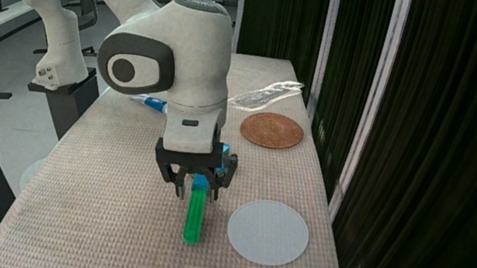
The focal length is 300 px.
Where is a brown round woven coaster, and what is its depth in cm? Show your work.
Pixel: (252, 129)
Edges: (239, 130), (302, 130)
Size in the image = 302 - 239 = 63 px
Physical size ≈ 16.7 cm
Depth = focal length · physical size / size in the image = 300 · 16.7 / 63 = 79.5 cm
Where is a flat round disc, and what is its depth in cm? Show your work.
Pixel: (261, 219)
Edges: (227, 232), (308, 232)
Size in the image = 308 - 227 = 81 px
Physical size ≈ 14.5 cm
Depth = focal length · physical size / size in the image = 300 · 14.5 / 81 = 53.7 cm
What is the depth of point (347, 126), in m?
0.886
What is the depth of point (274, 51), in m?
1.427
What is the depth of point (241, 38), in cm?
160.8
